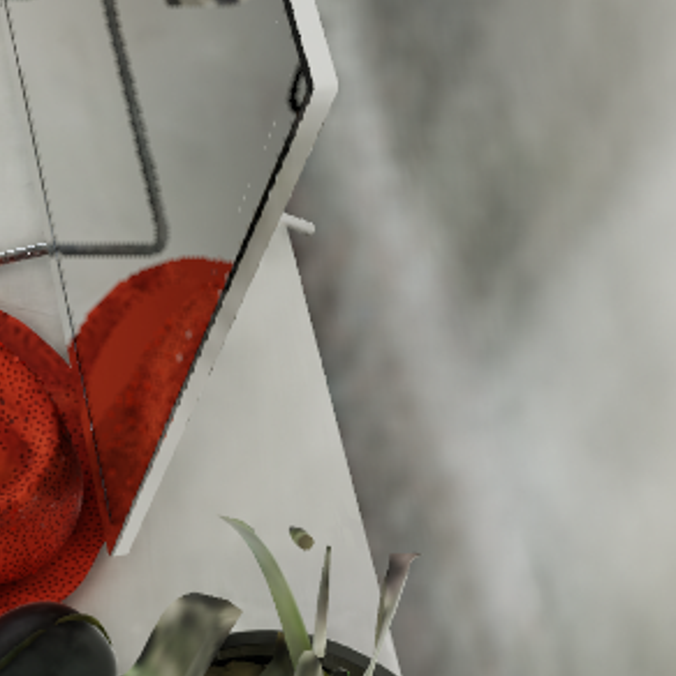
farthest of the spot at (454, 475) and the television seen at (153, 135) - The spot at (454, 475).
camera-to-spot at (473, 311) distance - 120.8 cm.
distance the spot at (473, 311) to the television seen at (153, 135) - 37.5 cm.
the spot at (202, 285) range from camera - 84.1 cm.
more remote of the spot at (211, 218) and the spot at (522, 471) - The spot at (522, 471).
